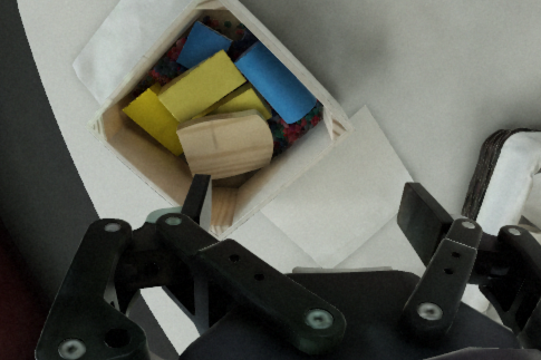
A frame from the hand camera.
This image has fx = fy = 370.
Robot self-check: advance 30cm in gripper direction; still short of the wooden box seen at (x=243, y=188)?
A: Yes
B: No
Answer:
B: No
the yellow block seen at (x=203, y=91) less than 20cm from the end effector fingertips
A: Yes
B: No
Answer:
A: Yes
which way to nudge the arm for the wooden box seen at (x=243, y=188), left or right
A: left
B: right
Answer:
A: left
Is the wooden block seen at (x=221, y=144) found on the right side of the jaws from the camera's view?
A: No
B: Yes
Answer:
A: No
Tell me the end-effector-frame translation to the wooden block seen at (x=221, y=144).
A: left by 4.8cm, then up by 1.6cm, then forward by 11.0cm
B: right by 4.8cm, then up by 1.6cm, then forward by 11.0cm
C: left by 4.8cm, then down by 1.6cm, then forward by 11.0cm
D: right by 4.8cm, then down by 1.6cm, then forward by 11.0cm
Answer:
C: left by 4.8cm, then down by 1.6cm, then forward by 11.0cm
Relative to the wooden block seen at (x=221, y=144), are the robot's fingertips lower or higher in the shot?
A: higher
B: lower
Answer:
B: lower
